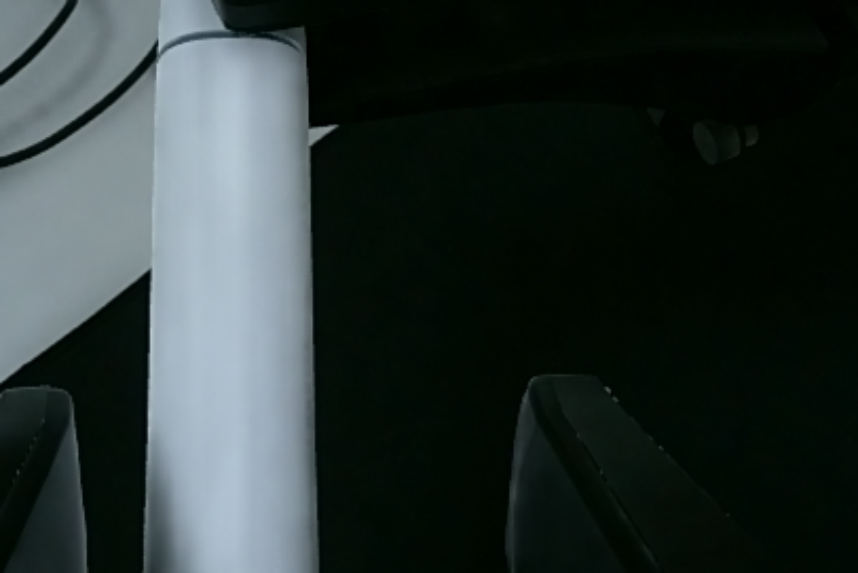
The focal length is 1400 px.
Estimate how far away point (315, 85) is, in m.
0.16
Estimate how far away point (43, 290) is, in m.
0.32
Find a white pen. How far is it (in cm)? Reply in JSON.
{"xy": [244, 307], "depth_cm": 12.8}
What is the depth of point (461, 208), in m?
0.33
